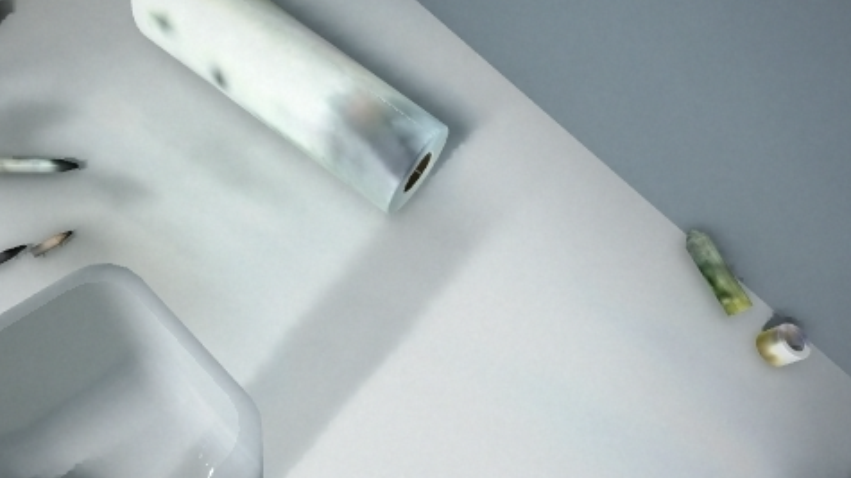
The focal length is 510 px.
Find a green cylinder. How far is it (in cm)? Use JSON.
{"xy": [704, 260], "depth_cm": 57.3}
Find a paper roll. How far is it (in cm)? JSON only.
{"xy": [266, 42], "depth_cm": 45.5}
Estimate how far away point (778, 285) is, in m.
0.570
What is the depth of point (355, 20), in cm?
63.1
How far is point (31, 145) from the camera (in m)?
0.468
